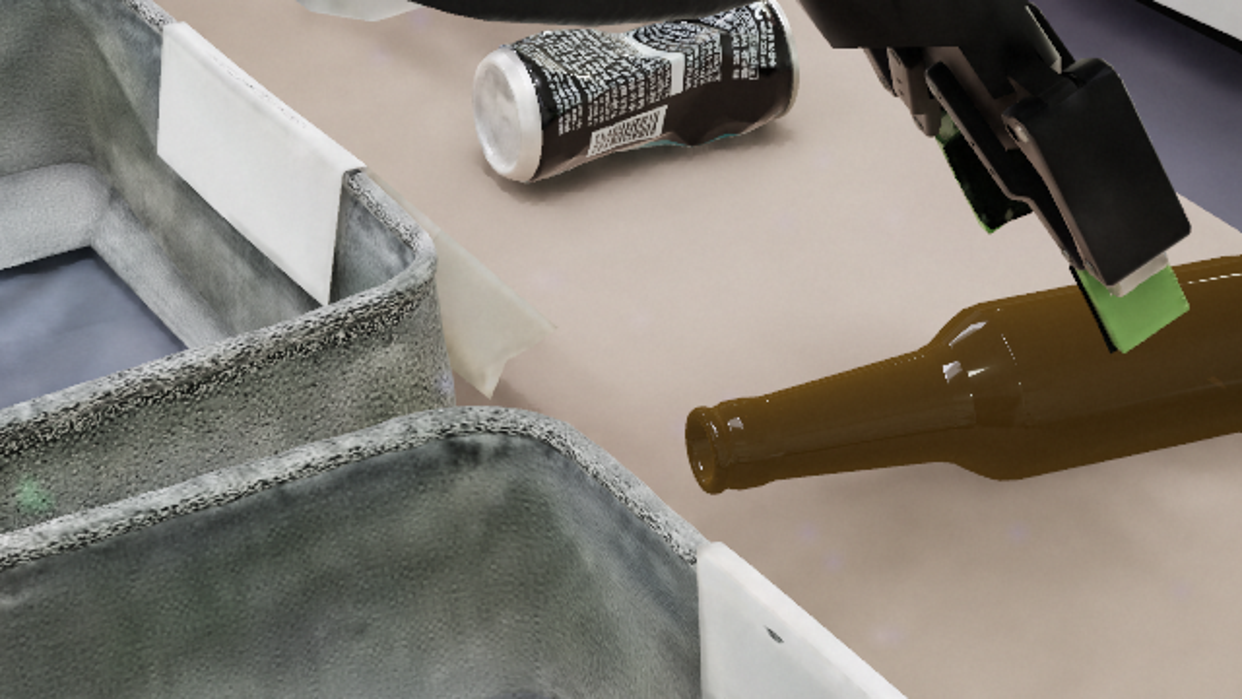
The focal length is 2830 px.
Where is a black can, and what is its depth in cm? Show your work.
Pixel: (608, 88)
Edges: (473, 120), (797, 50)
Size in the image = sqrt((797 - 473)^2 + (120 - 50)^2) = 331 px
Actual size: about 12.2 cm
Distance from the camera = focal length * actual size / size in the image = 2830 * 12.2 / 331 = 104.3 cm
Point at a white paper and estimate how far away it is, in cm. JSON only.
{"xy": [488, 325], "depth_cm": 84.6}
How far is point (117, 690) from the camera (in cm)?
65.4
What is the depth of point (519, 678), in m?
0.697
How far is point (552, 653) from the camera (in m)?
0.694
